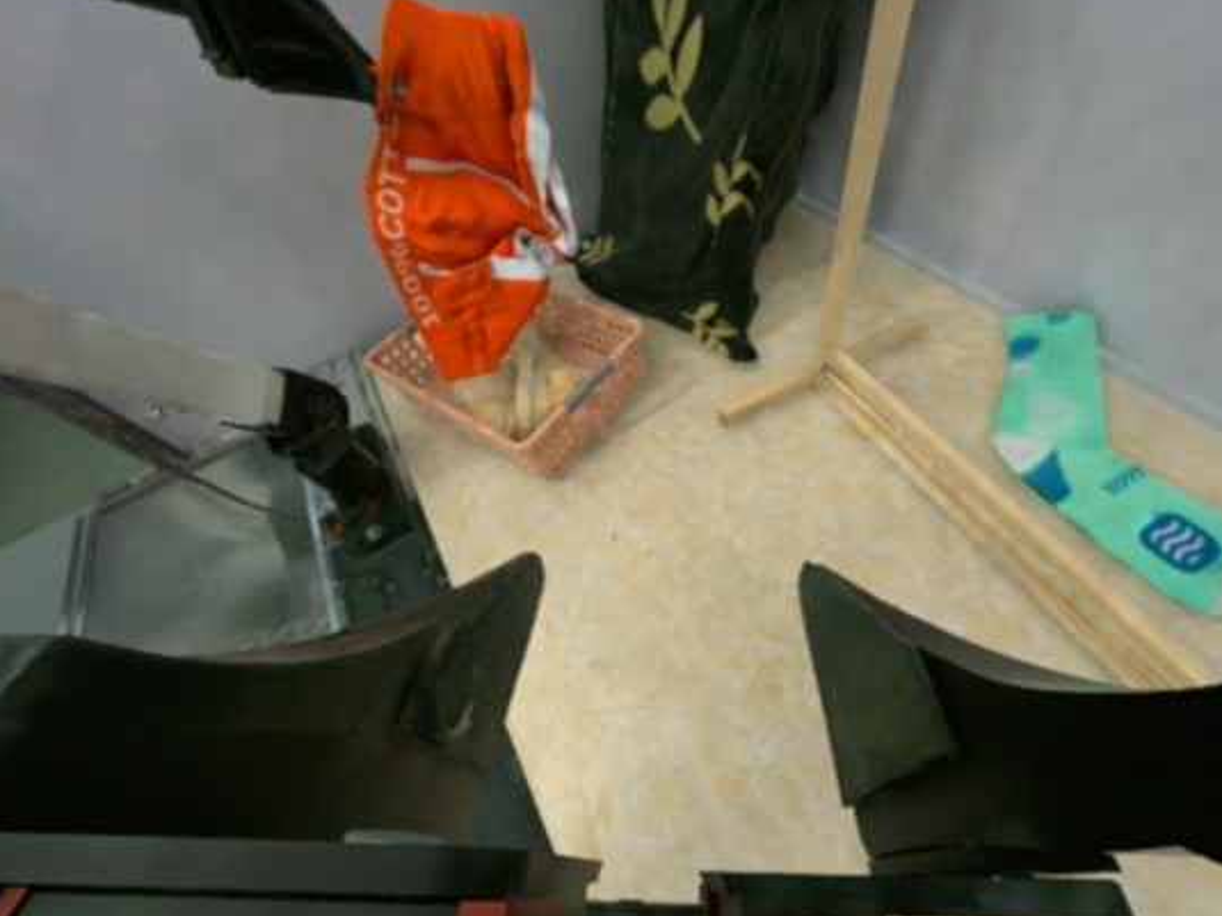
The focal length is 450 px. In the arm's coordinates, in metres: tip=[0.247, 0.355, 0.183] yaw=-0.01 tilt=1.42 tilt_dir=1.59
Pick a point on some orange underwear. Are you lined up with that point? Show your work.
Orange underwear: pixel (451, 90)
Going straight down, the gripper lands at: (715, 693)
Error right in the picture ≈ -0.187 m
Error up in the picture ≈ 0.403 m
Picture right, in the arm's axes = (cos(yaw), sin(yaw)) = (cos(-0.01), sin(-0.01)) = (1.000, -0.010)
Picture up, in the arm's axes = (-sin(yaw), cos(yaw)) = (0.010, 1.000)
Move = error right × picture right + error up × picture up = -0.187 × (1.000, -0.010) + 0.403 × (0.010, 1.000) = (-0.183, 0.405) m
Target = tip + move = (0.247, 0.355) + (-0.183, 0.405) = (0.064, 0.760) m
Length of the move = √((-0.183)² + 0.405²) = 0.444 m
Lined up (within 0.02 m)? 0.444 ≥ 0.02, so no
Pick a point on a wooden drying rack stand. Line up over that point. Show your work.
Wooden drying rack stand: pixel (1113, 638)
Going straight down, the gripper lands at: (715, 693)
Error right in the picture ≈ 0.304 m
Error up in the picture ≈ 0.040 m
Picture right, in the arm's axes = (cos(yaw), sin(yaw)) = (cos(-0.01), sin(-0.01)) = (1.000, -0.010)
Picture up, in the arm's axes = (-sin(yaw), cos(yaw)) = (0.010, 1.000)
Move = error right × picture right + error up × picture up = 0.304 × (1.000, -0.010) + 0.040 × (0.010, 1.000) = (0.304, 0.037) m
Target = tip + move = (0.247, 0.355) + (0.304, 0.037) = (0.551, 0.392) m
Length of the move = √(0.304² + 0.037²) = 0.306 m
Lined up before the move (within 0.02 m)? 0.306 ≥ 0.02, so no
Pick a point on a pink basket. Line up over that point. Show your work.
Pink basket: pixel (544, 462)
Going straight down, the gripper lands at: (715, 693)
Error right in the picture ≈ -0.179 m
Error up in the picture ≈ 0.230 m
Picture right, in the arm's axes = (cos(yaw), sin(yaw)) = (cos(-0.01), sin(-0.01)) = (1.000, -0.010)
Picture up, in the arm's axes = (-sin(yaw), cos(yaw)) = (0.010, 1.000)
Move = error right × picture right + error up × picture up = -0.179 × (1.000, -0.010) + 0.230 × (0.010, 1.000) = (-0.177, 0.232) m
Target = tip + move = (0.247, 0.355) + (-0.177, 0.232) = (0.070, 0.587) m
Length of the move = √((-0.177)² + 0.232²) = 0.292 m
Lined up before the move (within 0.02 m)? 0.292 ≥ 0.02, so no
